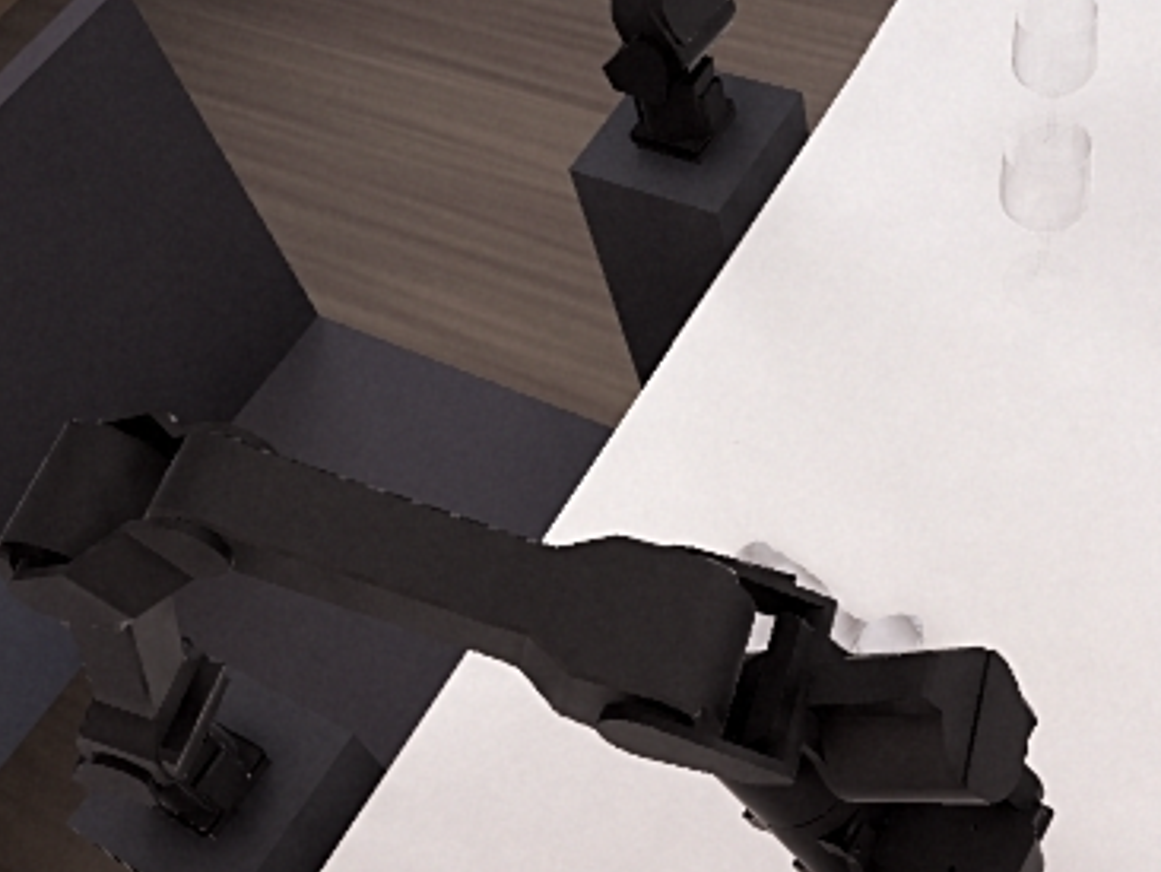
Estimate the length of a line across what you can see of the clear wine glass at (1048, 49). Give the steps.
Real span ≈ 5.5 cm
Endpoints: (1012, 49), (1096, 49)
Apparent span = 1096 - 1012 = 84 px
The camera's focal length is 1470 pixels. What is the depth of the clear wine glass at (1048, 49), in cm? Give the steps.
Distance from the camera = focal length × real span / apparent span = 1470 × 5.5 / 84 = 96.2 cm
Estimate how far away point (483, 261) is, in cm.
216.5
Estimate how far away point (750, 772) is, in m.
0.542
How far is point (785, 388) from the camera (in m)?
1.025
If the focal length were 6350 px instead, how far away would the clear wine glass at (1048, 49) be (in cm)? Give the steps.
Distance from the camera = focal length × real span / apparent span = 6350 × 5.5 / 84 = 415.8 cm
